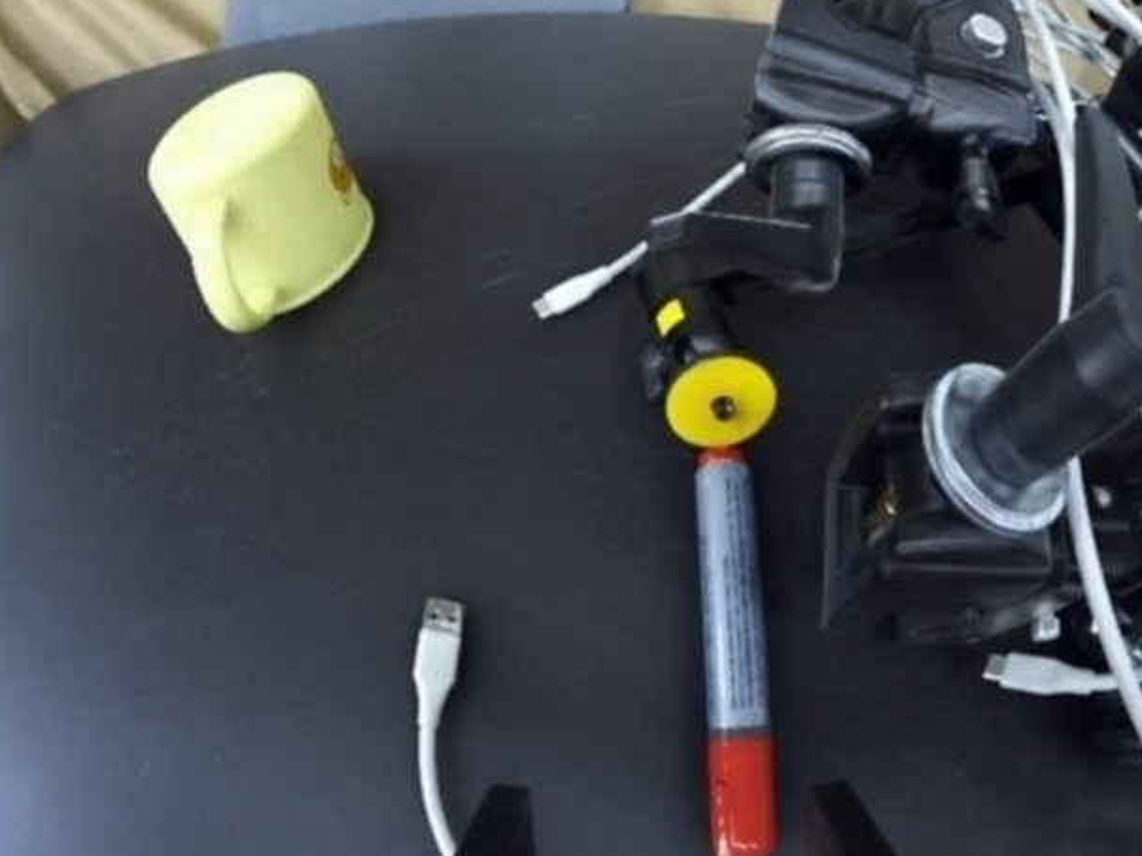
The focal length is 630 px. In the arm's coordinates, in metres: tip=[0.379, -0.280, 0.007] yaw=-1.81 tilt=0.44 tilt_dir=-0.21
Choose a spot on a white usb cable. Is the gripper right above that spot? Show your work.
White usb cable: at (1046, 681)
Where the gripper would land: (665, 806)
Offset right in the image ≈ 0.110 m
Offset up in the image ≈ 0.025 m
Image right, in the arm's axes = (cos(yaw), sin(yaw)) = (cos(-1.81), sin(-1.81)) = (-0.237, -0.972)
Image up, in the arm's axes = (-sin(yaw), cos(yaw)) = (0.972, -0.237)
Move = offset right * image right + offset up * image up = 0.110 * (-0.237, -0.972) + 0.025 * (0.972, -0.237) = (-0.002, -0.113) m
New position = tip + move = (0.379, -0.280) + (-0.002, -0.113) = (0.377, -0.393) m
Length of the move = sqrt((-0.002)^2 + (-0.113)^2) = 0.113 m
Lined up (within 0.02 m)? 0.113 >= 0.02, so no
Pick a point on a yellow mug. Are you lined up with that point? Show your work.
Yellow mug: at (267, 157)
Where the gripper would land: (665, 806)
Offset right in the image ≈ -0.157 m
Offset up in the image ≈ 0.209 m
Image right, in the arm's axes = (cos(yaw), sin(yaw)) = (cos(-1.81), sin(-1.81)) = (-0.237, -0.972)
Image up, in the arm's axes = (-sin(yaw), cos(yaw)) = (0.972, -0.237)
Move = offset right * image right + offset up * image up = -0.157 * (-0.237, -0.972) + 0.209 * (0.972, -0.237) = (0.240, 0.103) m
New position = tip + move = (0.379, -0.280) + (0.240, 0.103) = (0.619, -0.177) m
Length of the move = sqrt(0.240^2 + 0.103^2) = 0.261 m
Lined up (within 0.02 m)? 0.261 >= 0.02, so no
